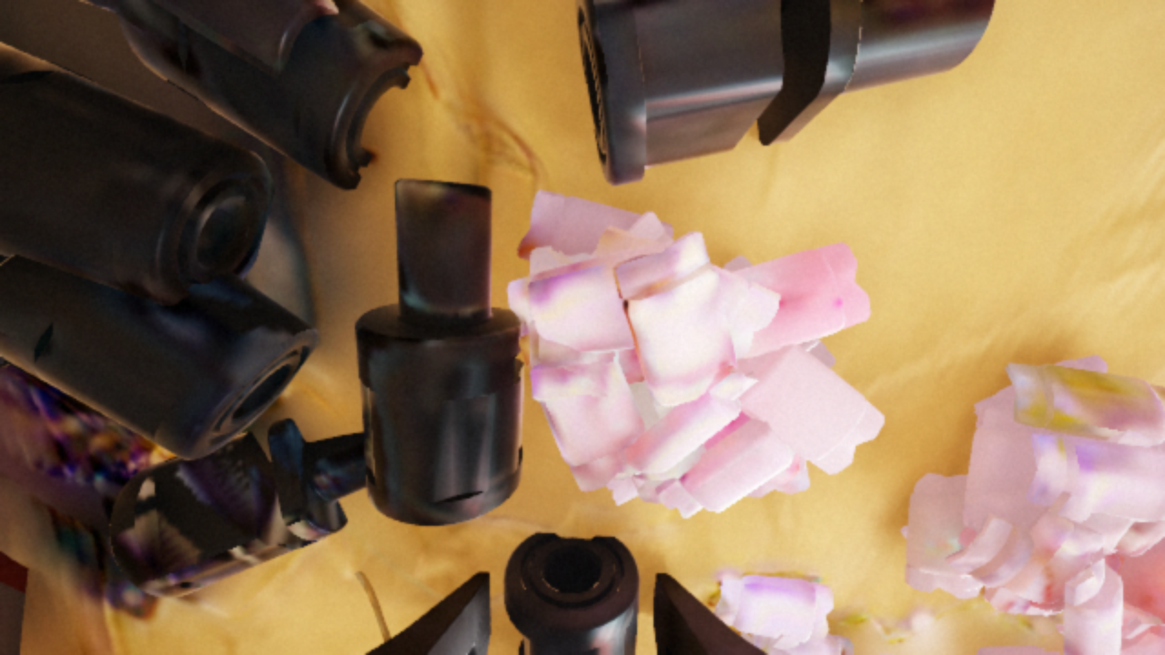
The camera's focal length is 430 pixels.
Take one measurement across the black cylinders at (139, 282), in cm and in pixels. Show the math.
True size ≈ 8.4 cm
Edge pixels: (61, 65), (244, 571)
Size in the image = √((244 - 61)² + (571 - 65)²) = 538 px
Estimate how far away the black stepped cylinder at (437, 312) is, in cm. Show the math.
True size ≈ 5.2 cm
Edge pixels: (432, 180), (447, 525)
Size in the image = √((447 - 432)² + (525 - 180)²) = 345 px
Depth = focal length × true size / size in the image = 430 × 5.2 / 345 = 6.5 cm
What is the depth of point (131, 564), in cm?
7.6
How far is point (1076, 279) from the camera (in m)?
0.082
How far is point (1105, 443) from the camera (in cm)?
7.6
